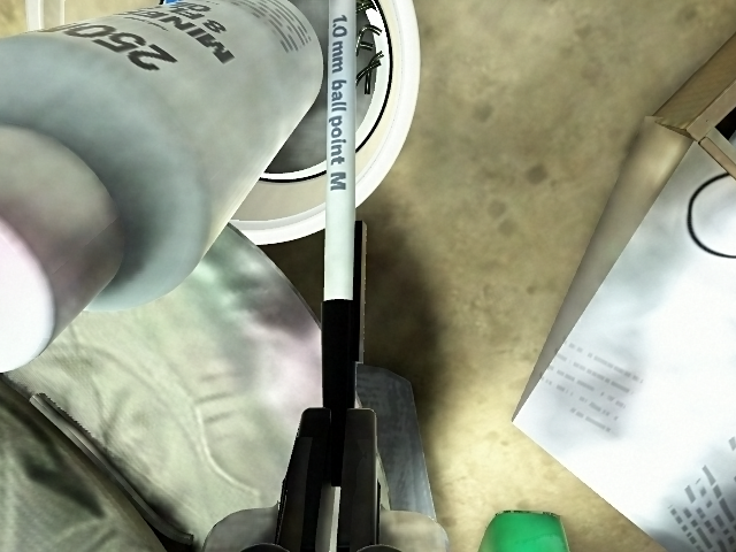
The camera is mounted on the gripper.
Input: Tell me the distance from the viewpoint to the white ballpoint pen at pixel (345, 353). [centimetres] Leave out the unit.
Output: 12.2
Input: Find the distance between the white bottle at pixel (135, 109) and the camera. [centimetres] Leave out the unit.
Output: 8.9
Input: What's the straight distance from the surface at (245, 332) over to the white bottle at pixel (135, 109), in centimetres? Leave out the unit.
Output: 10.9
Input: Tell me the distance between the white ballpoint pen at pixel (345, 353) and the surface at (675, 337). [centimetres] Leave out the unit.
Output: 18.2
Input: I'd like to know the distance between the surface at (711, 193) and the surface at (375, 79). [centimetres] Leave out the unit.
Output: 13.5
